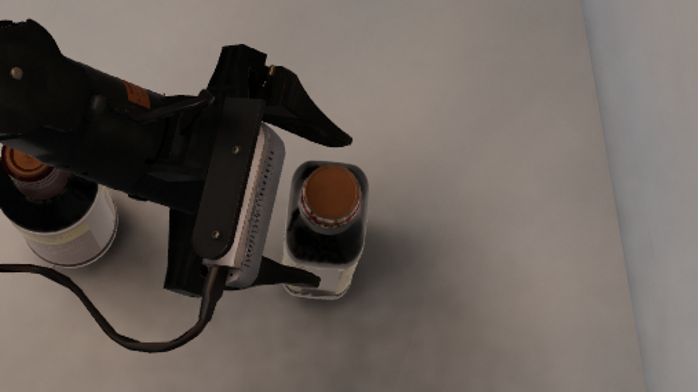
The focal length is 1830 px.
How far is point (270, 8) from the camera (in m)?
1.302
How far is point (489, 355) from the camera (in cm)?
126.3
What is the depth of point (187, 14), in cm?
129.5
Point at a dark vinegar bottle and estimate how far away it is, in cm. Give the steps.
Location: (333, 215)
Opposite edges: (285, 225), (364, 234)
Apparent size = sqrt((364 - 285)^2 + (234 - 225)^2) = 80 px
Actual size ≈ 4.8 cm
Depth = focal length * actual size / apparent size = 1830 * 4.8 / 80 = 109.8 cm
